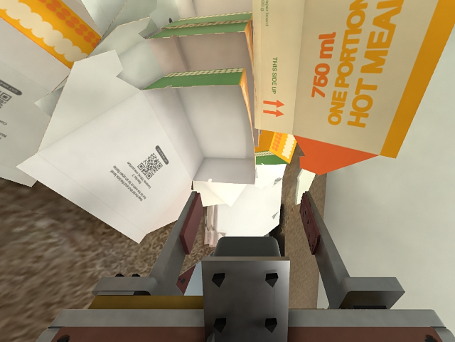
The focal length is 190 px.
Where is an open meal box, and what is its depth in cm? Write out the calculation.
Location: (127, 130)
Edge pixels: (107, 224), (193, 71)
Apparent size = √((193 − 107)² + (224 − 71)²) = 176 px
Real size ≈ 20.7 cm
Depth = focal length × real size ÷ apparent size = 190 × 20.7 ÷ 176 = 22.3 cm
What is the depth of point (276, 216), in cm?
67.4
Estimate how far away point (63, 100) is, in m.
0.146
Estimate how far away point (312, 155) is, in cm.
26.0
